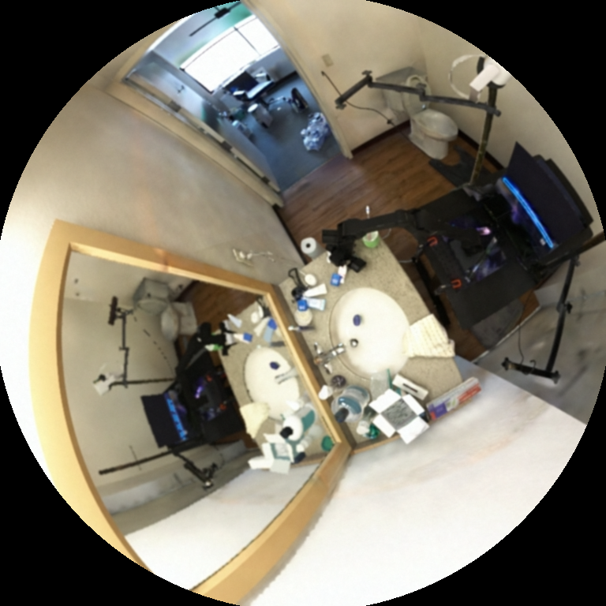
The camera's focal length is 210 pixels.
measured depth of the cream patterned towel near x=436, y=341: 0.727 m
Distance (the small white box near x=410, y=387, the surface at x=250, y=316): 0.685 m
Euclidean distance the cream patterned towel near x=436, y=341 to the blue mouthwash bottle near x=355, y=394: 0.388 m
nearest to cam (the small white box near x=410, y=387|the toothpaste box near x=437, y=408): The toothpaste box
